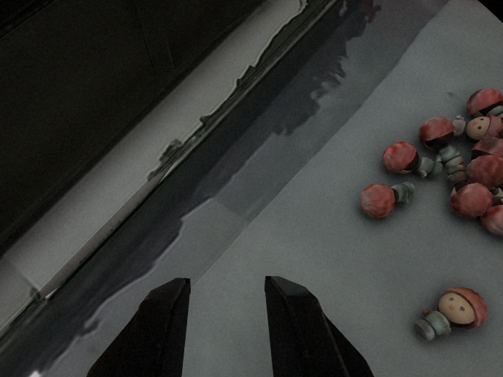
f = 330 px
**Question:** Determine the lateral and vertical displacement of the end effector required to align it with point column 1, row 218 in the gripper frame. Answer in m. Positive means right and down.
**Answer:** -0.132, 0.012

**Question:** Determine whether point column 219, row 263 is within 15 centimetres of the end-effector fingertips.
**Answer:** yes

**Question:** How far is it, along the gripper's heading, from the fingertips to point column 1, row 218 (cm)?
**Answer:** 8.4

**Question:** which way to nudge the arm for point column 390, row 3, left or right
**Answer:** right

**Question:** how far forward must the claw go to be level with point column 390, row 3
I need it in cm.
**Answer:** 24.3

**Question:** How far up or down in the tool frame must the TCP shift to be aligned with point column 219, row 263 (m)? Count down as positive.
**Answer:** 0.034

